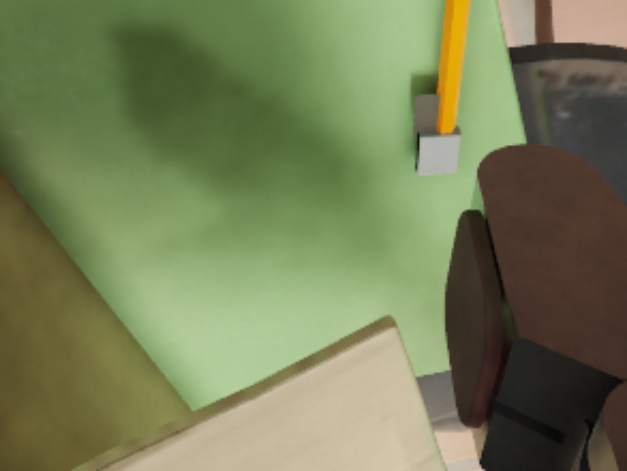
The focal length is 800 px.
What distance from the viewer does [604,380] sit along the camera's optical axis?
0.360ft

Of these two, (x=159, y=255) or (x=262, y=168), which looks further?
(x=159, y=255)

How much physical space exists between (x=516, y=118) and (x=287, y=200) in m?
0.092

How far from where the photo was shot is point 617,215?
132mm

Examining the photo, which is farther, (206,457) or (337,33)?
(337,33)

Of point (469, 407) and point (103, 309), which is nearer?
point (469, 407)

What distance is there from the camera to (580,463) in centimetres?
11.1

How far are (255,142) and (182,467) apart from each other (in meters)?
0.141

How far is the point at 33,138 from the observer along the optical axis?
288 mm

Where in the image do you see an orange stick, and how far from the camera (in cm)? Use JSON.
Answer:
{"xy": [439, 110], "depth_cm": 28.3}

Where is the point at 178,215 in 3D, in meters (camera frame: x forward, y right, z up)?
(0.324, -0.055, 0.008)

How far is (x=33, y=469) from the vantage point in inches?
10.65

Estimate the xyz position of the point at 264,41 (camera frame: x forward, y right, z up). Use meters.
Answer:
(0.264, -0.016, 0.064)

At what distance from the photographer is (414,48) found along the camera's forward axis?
270mm

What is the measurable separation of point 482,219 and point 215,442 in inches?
3.54

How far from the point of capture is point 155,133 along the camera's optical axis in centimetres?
29.0

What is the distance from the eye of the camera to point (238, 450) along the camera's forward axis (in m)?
0.194

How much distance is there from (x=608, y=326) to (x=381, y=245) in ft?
0.756
